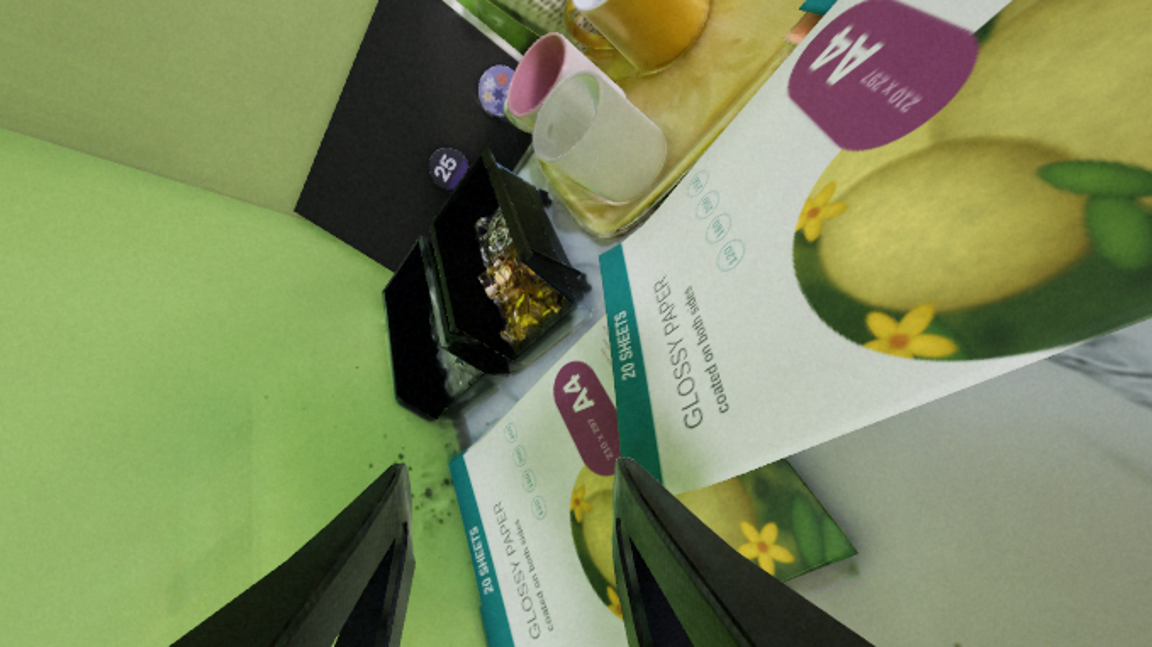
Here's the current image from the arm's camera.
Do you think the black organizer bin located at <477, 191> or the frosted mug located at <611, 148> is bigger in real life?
the black organizer bin
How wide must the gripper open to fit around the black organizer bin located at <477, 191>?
roughly 5.8 in
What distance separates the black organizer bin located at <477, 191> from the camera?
roughly 19.8 in
